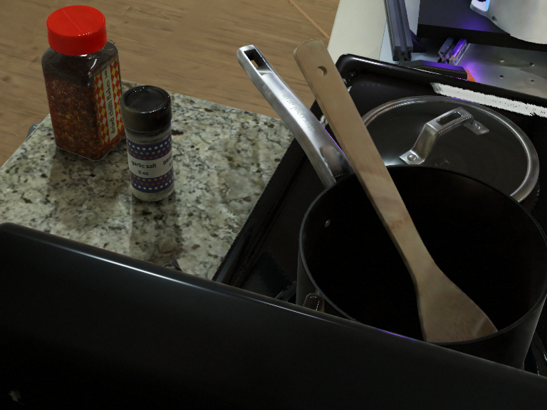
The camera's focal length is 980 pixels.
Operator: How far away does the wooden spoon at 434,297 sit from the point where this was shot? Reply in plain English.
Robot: Around 0.721 meters.
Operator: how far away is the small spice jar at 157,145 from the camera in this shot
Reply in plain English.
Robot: Maybe 0.922 meters.
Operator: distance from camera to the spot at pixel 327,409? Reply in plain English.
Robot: I'd estimate 0.387 meters.
